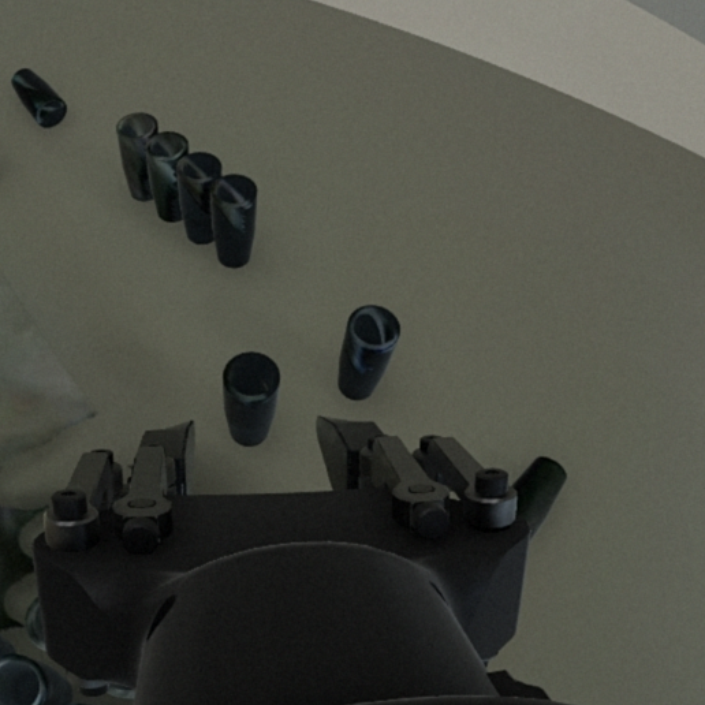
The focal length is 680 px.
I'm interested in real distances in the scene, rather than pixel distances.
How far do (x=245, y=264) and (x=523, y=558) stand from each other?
277mm

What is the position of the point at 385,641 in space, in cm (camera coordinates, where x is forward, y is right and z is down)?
(7.0, 0.4, 3.1)

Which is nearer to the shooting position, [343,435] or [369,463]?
[369,463]

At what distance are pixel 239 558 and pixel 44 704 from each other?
0.17 m

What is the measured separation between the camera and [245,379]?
0.30 meters

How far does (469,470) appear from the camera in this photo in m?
0.14

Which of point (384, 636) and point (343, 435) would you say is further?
point (343, 435)

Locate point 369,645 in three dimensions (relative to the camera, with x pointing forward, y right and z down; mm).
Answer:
(69, 3, 31)

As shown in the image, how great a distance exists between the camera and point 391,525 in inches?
5.07

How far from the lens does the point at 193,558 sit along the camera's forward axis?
112mm

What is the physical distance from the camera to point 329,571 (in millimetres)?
85

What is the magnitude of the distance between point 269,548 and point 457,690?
3.7 centimetres

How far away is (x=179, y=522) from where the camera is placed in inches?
4.97

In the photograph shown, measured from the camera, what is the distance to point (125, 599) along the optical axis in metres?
0.10

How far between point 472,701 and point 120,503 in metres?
0.09

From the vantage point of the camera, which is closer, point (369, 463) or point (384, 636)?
point (384, 636)

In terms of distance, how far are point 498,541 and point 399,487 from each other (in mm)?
22

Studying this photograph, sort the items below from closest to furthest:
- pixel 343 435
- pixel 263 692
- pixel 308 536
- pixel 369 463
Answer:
pixel 263 692 < pixel 308 536 < pixel 369 463 < pixel 343 435

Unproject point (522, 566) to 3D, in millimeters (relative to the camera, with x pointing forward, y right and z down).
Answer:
(124, 33, 41)

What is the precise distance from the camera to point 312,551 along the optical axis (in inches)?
3.57

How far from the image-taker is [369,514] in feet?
0.44

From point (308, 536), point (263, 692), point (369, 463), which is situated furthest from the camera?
point (369, 463)
